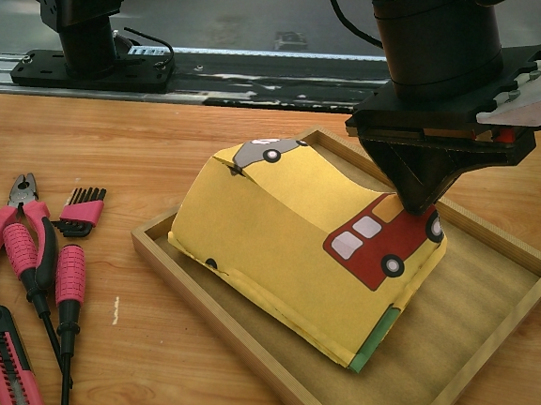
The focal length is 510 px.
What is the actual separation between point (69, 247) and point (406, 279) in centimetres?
26.4

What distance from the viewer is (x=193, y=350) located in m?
0.37

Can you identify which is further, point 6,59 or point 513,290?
point 6,59

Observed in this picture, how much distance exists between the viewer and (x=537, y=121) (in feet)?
0.73

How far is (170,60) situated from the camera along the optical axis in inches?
24.77

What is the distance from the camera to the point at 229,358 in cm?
36.7

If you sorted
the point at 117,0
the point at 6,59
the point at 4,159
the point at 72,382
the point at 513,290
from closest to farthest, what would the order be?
the point at 72,382 → the point at 513,290 → the point at 4,159 → the point at 117,0 → the point at 6,59

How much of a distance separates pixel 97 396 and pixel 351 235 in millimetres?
207

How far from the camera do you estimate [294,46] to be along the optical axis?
713 millimetres

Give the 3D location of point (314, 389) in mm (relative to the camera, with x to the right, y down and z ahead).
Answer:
(29, 126, 344)

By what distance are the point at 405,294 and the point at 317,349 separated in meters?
0.07

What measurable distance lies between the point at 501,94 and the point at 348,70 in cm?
42.9

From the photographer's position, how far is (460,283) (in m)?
0.41

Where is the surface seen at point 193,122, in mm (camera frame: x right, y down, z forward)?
(-88, -92, 578)

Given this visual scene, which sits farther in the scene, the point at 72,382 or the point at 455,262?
the point at 455,262

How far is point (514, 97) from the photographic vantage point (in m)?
0.24

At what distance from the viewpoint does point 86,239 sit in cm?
44.5
